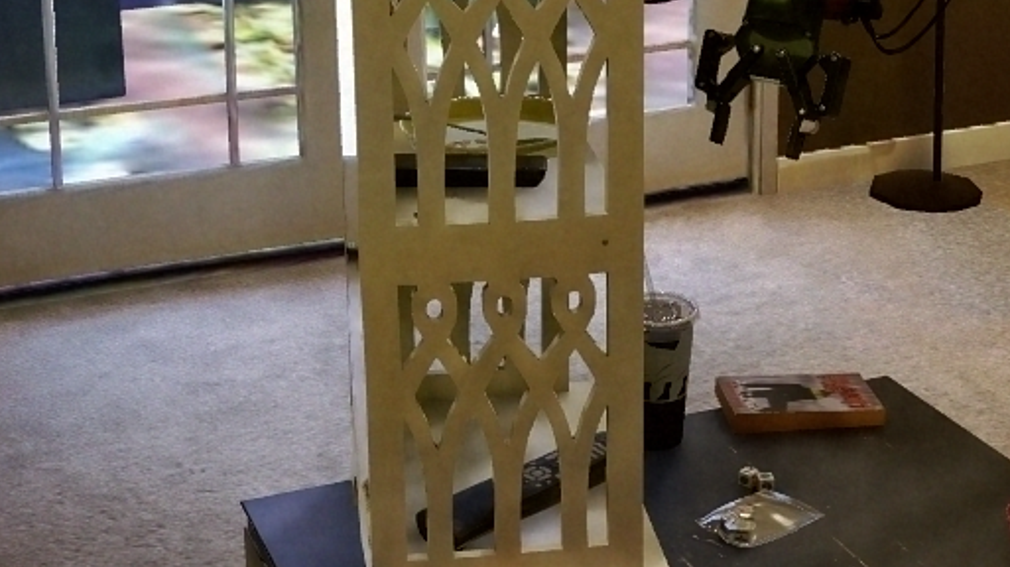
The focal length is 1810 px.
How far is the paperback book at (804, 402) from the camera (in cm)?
206.0
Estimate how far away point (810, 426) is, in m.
2.034
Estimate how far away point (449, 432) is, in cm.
151.5
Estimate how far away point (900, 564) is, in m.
1.753
